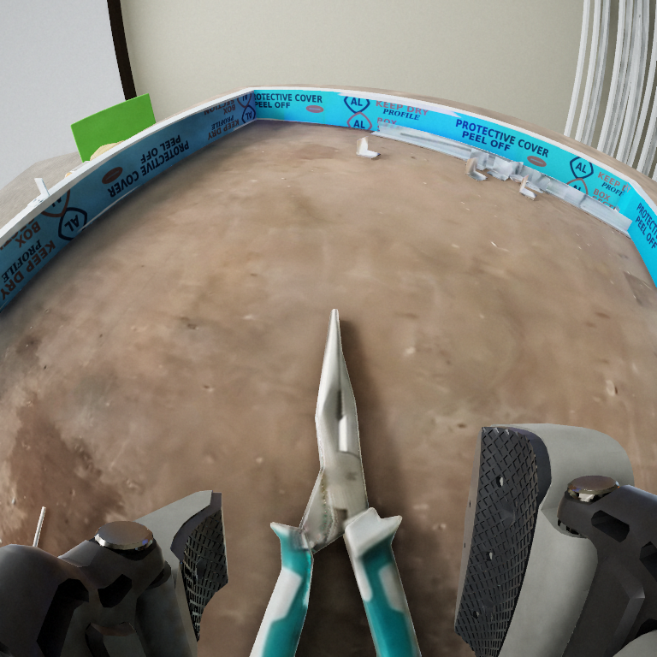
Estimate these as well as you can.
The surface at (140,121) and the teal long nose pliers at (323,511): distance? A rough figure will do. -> 153 cm
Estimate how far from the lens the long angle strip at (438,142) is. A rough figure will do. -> 35 cm
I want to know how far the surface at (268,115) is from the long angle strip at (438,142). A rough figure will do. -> 26 cm
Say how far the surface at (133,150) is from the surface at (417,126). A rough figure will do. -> 35 cm
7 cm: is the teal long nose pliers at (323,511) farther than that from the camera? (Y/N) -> Y
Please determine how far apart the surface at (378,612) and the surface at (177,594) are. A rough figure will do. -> 8 cm
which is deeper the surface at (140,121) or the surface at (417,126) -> the surface at (140,121)
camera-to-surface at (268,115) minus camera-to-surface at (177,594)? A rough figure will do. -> 39 cm
